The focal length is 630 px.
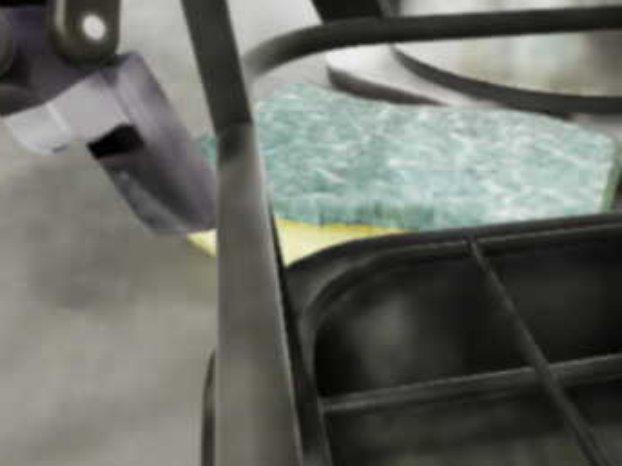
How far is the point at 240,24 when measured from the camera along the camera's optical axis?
1.202ft

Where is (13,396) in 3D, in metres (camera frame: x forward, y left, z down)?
(0.145, 0.063, 0.033)

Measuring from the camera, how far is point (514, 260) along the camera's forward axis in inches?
4.38

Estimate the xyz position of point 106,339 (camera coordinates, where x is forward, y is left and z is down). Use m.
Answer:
(0.157, 0.048, 0.023)

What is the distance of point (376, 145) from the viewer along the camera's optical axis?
0.176m

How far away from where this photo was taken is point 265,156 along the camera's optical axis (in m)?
0.171

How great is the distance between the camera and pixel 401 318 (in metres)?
0.112

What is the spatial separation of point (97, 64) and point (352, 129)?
3.66 inches

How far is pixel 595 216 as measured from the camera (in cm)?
11.4

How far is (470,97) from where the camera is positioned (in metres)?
0.233

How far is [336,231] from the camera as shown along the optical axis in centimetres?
15.9

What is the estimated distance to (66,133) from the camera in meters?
0.105

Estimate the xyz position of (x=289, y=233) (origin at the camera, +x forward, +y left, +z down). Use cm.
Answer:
(16.2, 0.5, -0.2)

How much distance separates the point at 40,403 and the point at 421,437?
0.271 ft
